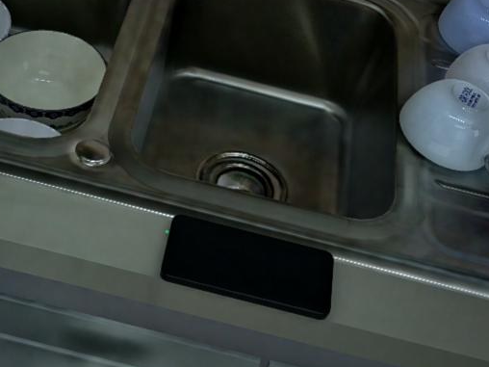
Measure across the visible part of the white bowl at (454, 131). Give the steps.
Actual size ≈ 9.5 cm
Edge pixels: (428, 158), (475, 86)
Size in pixels = √((475 - 428)² + (158 - 86)²) = 86 px
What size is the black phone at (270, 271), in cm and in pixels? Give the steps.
Actual size ≈ 15.4 cm
Edge pixels: (165, 245), (332, 287)
Size in pixels = √((332 - 165)² + (287 - 245)²) = 172 px
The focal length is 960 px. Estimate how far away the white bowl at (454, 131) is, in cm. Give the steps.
Distance from the camera = focal length × actual size / size in pixels = 960 × 9.5 / 86 = 106.0 cm
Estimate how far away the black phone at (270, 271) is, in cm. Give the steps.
Distance from the camera = focal length × actual size / size in pixels = 960 × 15.4 / 172 = 86.0 cm
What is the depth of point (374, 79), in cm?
123.5
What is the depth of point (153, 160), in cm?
120.5
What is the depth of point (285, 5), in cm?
124.3
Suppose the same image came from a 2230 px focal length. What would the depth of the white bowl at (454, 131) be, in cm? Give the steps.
Distance from the camera = focal length × actual size / size in pixels = 2230 × 9.5 / 86 = 246.3 cm
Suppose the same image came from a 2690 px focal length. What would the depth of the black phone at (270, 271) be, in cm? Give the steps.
Distance from the camera = focal length × actual size / size in pixels = 2690 × 15.4 / 172 = 240.8 cm
